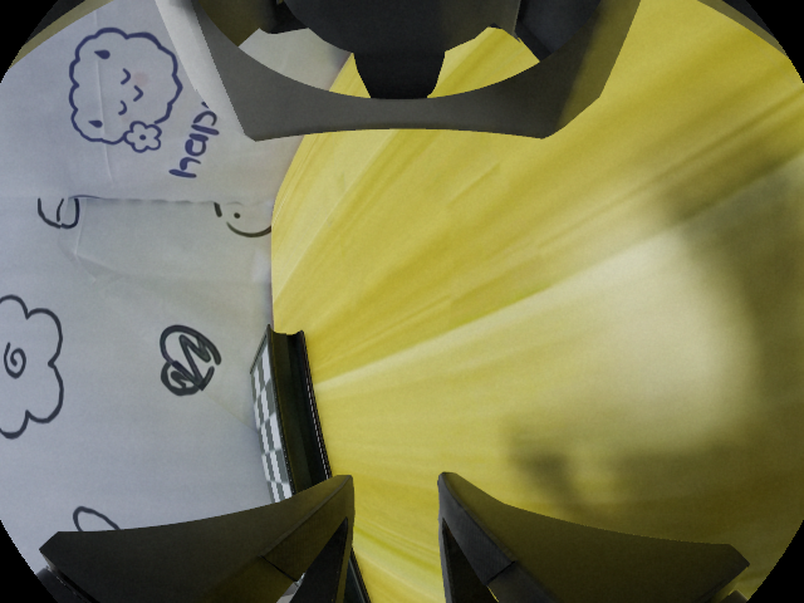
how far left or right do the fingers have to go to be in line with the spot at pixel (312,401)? Looks like 0.087 m left.
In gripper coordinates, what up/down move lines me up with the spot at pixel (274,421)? It's 0.072 m down in the gripper's frame.
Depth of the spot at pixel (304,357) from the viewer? Roughly 0.312 m from the viewpoint.
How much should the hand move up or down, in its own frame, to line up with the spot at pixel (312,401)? Shift 0.051 m down.
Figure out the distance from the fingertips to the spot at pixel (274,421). About 0.246 m from the spot at pixel (274,421).
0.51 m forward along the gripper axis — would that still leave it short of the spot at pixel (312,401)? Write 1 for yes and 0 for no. 0
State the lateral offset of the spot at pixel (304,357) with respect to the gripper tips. Approximately 0.099 m left.
